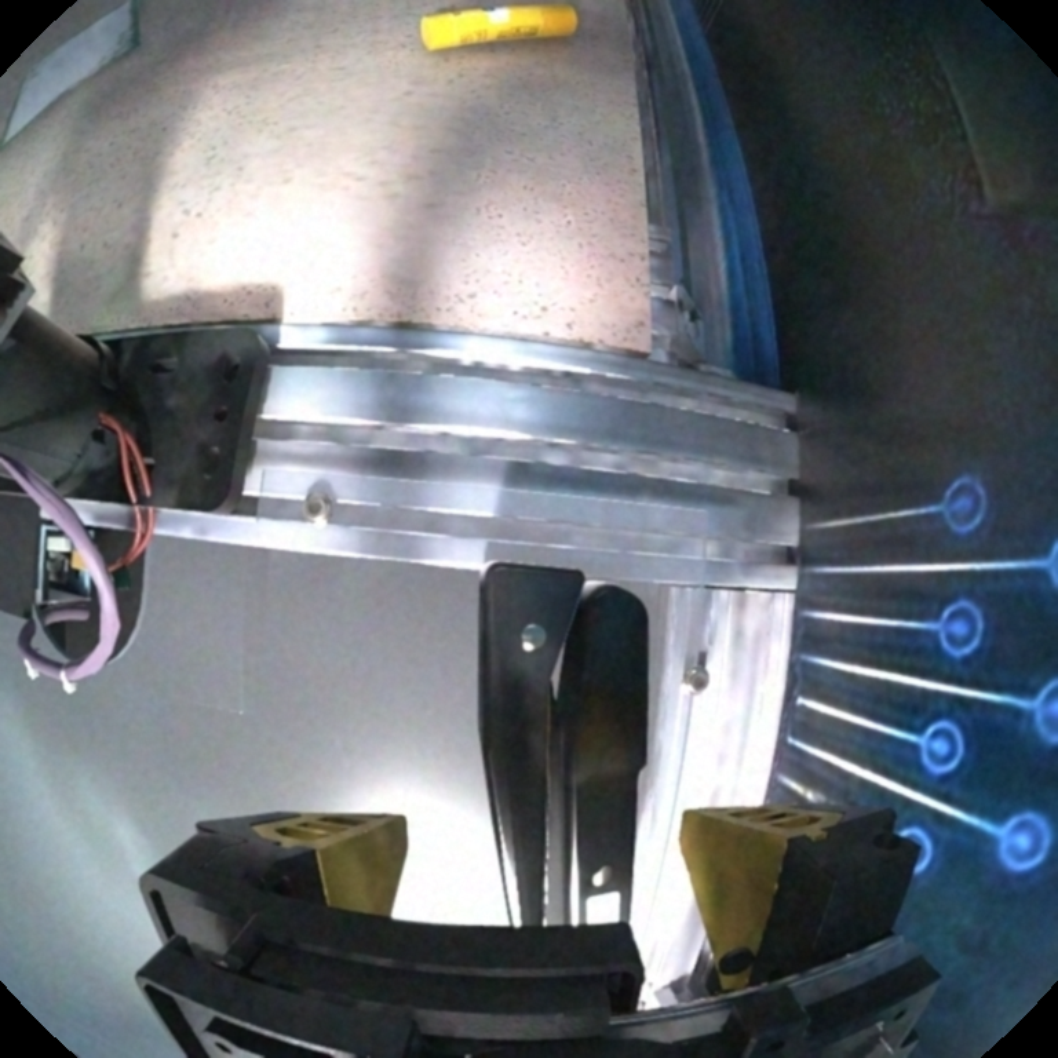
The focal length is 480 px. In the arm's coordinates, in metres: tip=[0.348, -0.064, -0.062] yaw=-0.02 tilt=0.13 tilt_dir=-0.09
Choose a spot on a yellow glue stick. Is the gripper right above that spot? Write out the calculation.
Yellow glue stick: pixel (474, 19)
Going straight down, the gripper lands at: (538, 811)
Error right in the picture ~ -0.035 m
Error up in the picture ~ 0.392 m
Picture right, in the arm's axes = (cos(yaw), sin(yaw)) = (cos(-0.02), sin(-0.02)) = (1.000, -0.020)
Picture up, in the arm's axes = (-sin(yaw), cos(yaw)) = (0.020, 1.000)
Move = error right * picture right + error up * picture up = -0.035 * (1.000, -0.020) + 0.392 * (0.020, 1.000) = (-0.027, 0.393) m
Target = tip + move = (0.348, -0.064) + (-0.027, 0.393) = (0.321, 0.329) m
Distance to move = sqrt((-0.027)**2 + 0.393**2) = 0.394 m
Lined up (within 0.02 m)? 0.394 >= 0.02, so no
